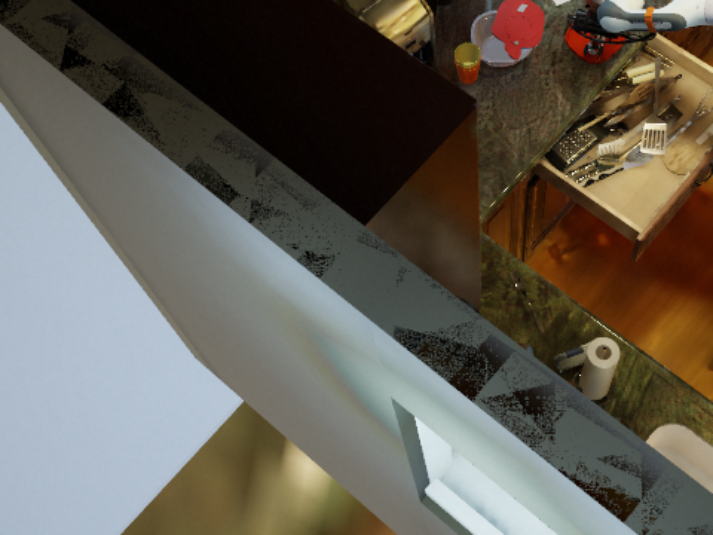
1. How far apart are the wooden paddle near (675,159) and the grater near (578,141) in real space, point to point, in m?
Roughly 0.30 m in a straight line.
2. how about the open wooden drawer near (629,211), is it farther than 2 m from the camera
Yes
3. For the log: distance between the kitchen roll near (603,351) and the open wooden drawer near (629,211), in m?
Just about 0.78 m.
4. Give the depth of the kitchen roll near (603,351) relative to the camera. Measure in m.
Roughly 2.72 m.
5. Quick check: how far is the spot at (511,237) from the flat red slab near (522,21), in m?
Roughly 0.72 m in a straight line.
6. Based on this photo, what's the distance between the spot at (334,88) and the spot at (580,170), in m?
It's about 1.74 m.
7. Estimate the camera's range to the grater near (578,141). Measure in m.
The depth is 3.43 m.
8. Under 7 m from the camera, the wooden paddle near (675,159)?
Yes
